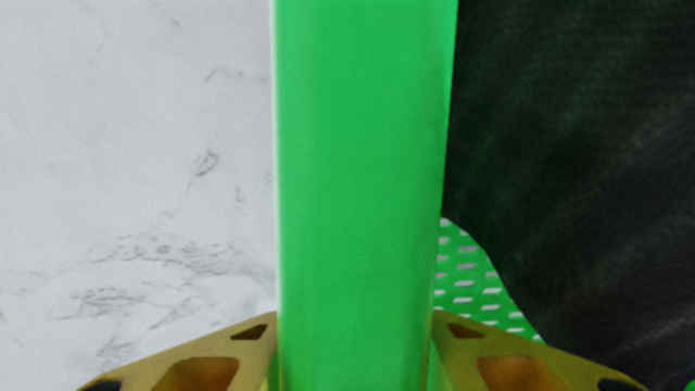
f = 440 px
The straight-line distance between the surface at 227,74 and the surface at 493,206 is 12.8 cm.
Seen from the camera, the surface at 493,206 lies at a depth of 9.8 cm.
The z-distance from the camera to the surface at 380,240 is 6.0 cm.
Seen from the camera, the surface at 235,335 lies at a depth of 7.7 cm.
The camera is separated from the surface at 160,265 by 20.1 cm.
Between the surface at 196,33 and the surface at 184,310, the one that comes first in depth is the surface at 196,33.
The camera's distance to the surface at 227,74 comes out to 18.1 cm.
